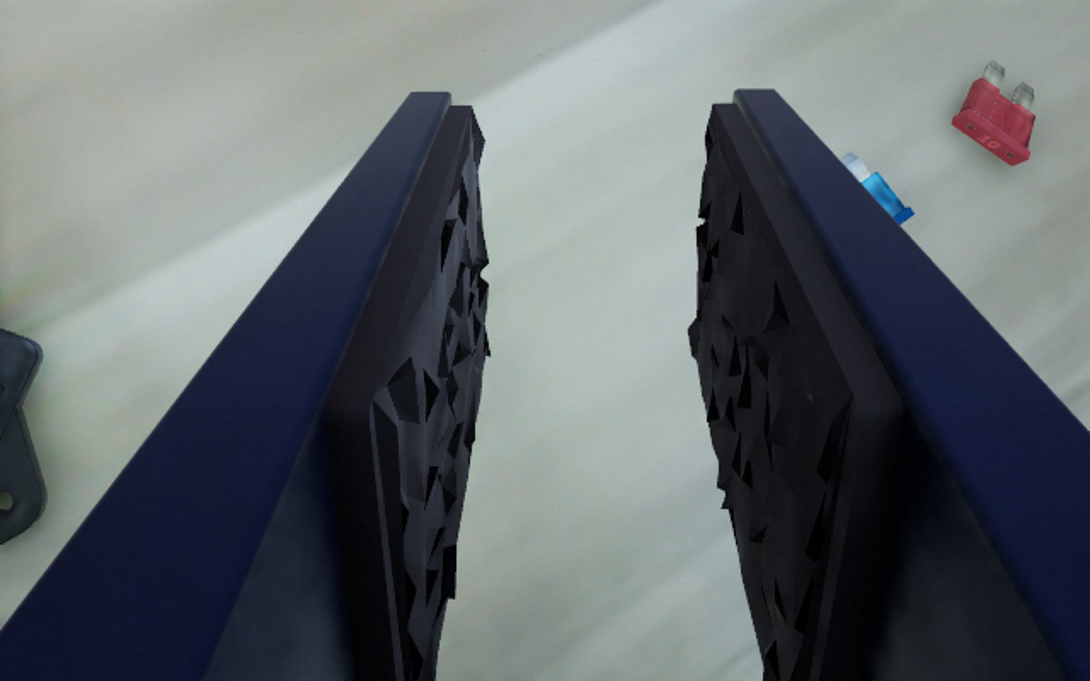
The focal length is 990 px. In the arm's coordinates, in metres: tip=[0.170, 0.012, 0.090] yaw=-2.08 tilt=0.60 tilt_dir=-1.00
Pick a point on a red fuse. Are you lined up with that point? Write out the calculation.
Red fuse: at (998, 125)
Where the gripper would land, going straight down: (418, 302)
Error right in the image ~ 0.130 m
Error up in the image ~ 0.043 m
Image right, in the arm's axes = (cos(yaw), sin(yaw)) = (cos(-2.08), sin(-2.08)) = (-0.487, -0.873)
Image up, in the arm's axes = (-sin(yaw), cos(yaw)) = (0.873, -0.487)
Move = error right * image right + error up * image up = 0.130 * (-0.487, -0.873) + 0.043 * (0.873, -0.487) = (-0.026, -0.134) m
New position = tip + move = (0.170, 0.012) + (-0.026, -0.134) = (0.144, -0.122) m
Distance to move = sqrt((-0.026)**2 + (-0.134)**2) = 0.136 m
Lined up (within 0.02 m)? 0.136 >= 0.02, so no
